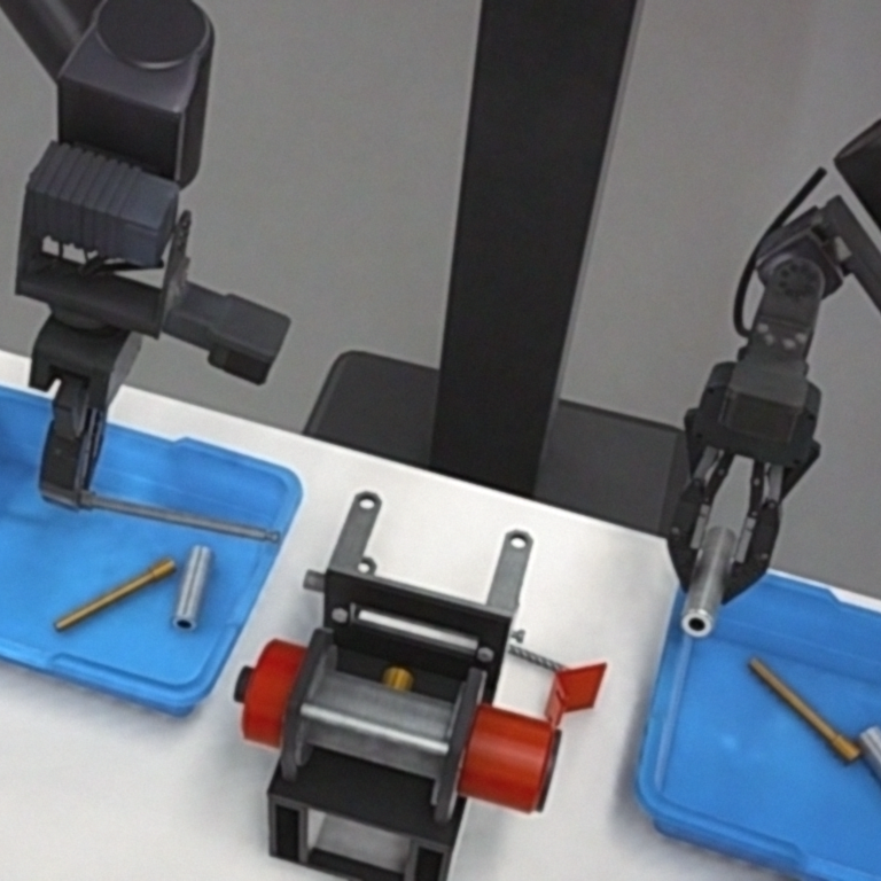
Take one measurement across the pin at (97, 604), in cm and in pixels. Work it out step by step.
Actual span ≈ 11.1 cm
Opposite edges: (55, 627), (174, 563)
Apparent span = √((174 − 55)² + (627 − 563)²) = 135 px
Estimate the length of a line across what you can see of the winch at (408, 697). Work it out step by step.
Actual span ≈ 20.5 cm
Opposite edges: (257, 659), (561, 737)
Apparent span = √((561 − 257)² + (737 − 659)²) = 314 px
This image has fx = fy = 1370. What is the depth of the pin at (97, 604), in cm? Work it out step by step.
Distance = focal length × actual span / apparent span = 1370 × 11.1 / 135 = 112.6 cm
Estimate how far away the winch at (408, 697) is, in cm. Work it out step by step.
Distance = focal length × actual span / apparent span = 1370 × 20.5 / 314 = 89.4 cm
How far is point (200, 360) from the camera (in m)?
2.37
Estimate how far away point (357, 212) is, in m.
2.65
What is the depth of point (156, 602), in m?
1.15
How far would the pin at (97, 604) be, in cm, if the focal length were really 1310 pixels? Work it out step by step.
Distance = focal length × actual span / apparent span = 1310 × 11.1 / 135 = 107.7 cm
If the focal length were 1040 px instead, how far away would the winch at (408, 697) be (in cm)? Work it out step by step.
Distance = focal length × actual span / apparent span = 1040 × 20.5 / 314 = 67.9 cm
